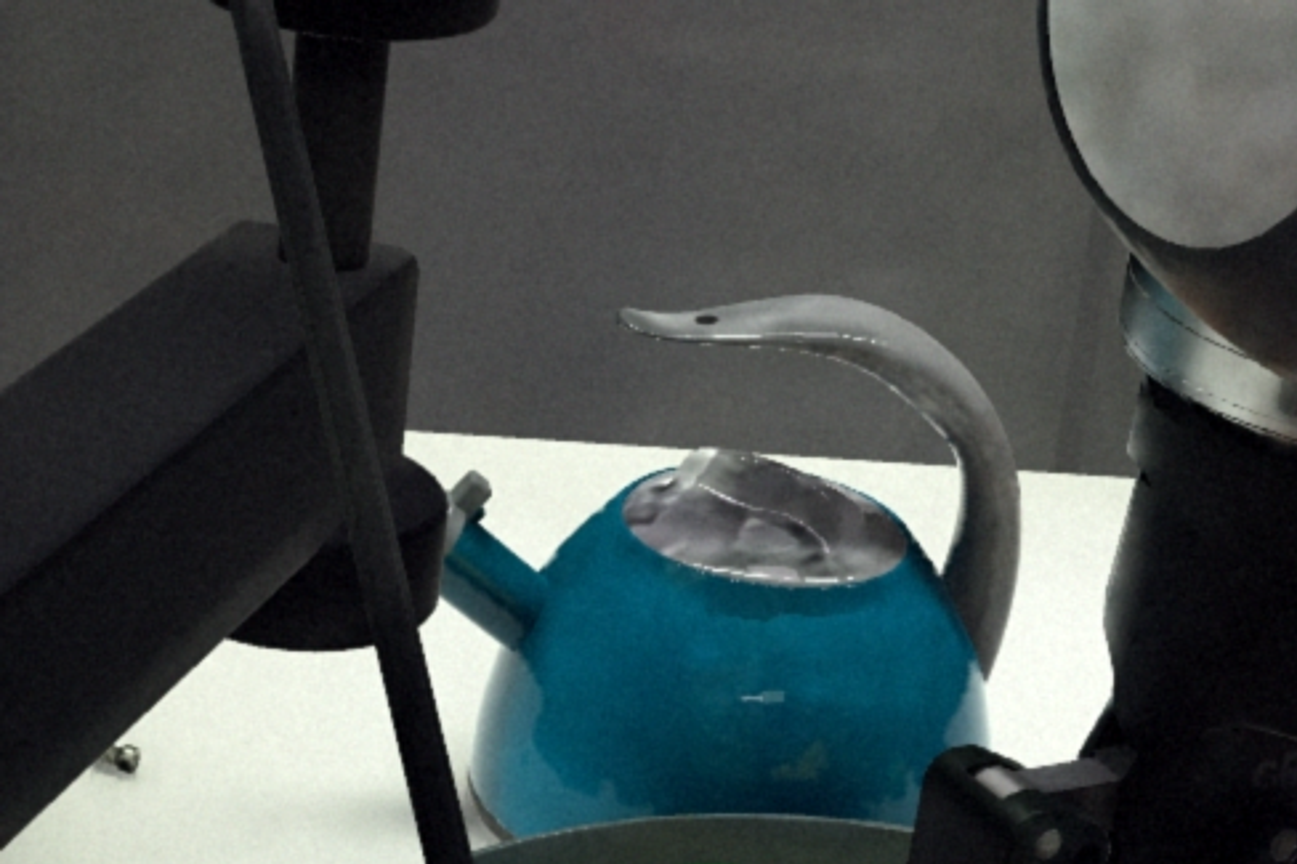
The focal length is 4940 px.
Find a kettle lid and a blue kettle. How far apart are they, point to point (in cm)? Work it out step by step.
Kettle lid: pixel (793, 535), depth ≈ 112.9 cm
Blue kettle: pixel (793, 692), depth ≈ 111.0 cm
Gap across the image ≈ 3.6 cm
Depth gap = 112.9 - 111.0 = 1.9 cm
Distance = sqrt(gap across the image^2 + depth gap^2) = sqrt(3.6^2 + 1.9^2) = 4.1 cm
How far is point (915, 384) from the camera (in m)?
1.122
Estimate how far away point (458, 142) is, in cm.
181.3
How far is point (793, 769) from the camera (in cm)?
111.0
